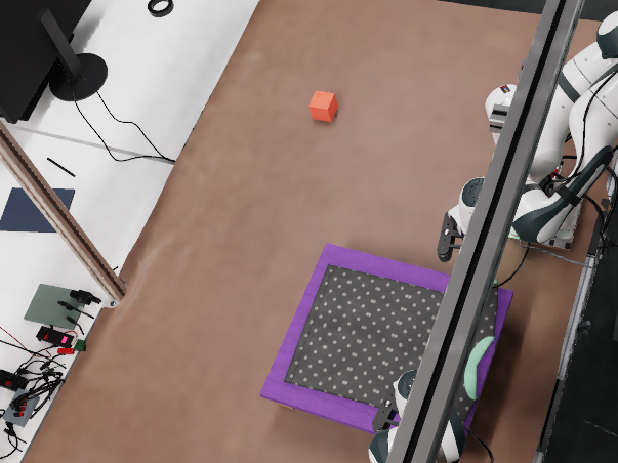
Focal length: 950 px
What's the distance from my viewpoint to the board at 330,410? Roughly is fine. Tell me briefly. It's about 2.2m away.
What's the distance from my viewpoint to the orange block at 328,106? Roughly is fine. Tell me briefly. It's about 2.7m away.
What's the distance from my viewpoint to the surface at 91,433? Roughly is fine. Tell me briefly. It's about 2.4m away.
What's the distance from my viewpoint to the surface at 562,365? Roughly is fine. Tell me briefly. It's about 2.3m away.
